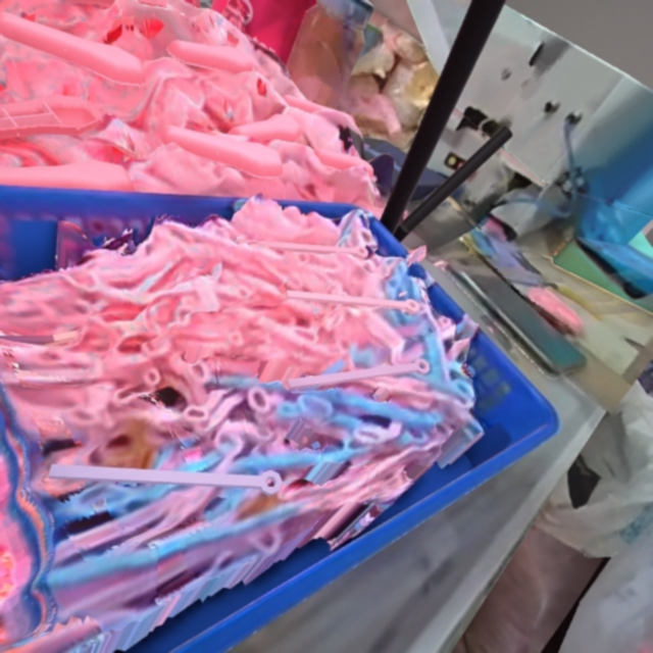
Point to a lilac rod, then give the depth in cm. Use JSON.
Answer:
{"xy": [210, 481], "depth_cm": 18.6}

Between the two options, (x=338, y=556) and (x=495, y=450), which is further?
(x=495, y=450)

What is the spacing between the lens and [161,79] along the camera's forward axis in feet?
1.010

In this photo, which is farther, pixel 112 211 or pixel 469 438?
pixel 469 438

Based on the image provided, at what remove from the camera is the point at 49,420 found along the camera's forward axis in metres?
0.179

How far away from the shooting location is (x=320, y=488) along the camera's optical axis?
7.83 inches

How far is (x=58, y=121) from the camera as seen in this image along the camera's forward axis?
26.2 centimetres

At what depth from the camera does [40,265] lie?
240 mm

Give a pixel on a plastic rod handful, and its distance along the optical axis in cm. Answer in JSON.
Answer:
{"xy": [202, 442], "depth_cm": 20.9}

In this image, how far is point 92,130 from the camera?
281 mm

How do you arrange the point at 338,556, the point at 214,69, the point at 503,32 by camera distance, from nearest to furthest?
the point at 338,556 → the point at 214,69 → the point at 503,32

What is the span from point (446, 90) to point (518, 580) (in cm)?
99.8

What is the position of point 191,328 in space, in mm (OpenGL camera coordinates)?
(-65, -1, -226)

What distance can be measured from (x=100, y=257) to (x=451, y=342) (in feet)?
0.647

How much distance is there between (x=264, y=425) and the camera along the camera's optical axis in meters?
0.219

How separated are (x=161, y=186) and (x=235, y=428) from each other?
164 millimetres

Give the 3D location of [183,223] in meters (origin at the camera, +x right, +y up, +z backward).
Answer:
(-0.083, 0.060, -0.271)

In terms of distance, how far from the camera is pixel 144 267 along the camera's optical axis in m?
0.245

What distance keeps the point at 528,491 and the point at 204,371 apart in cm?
23.1
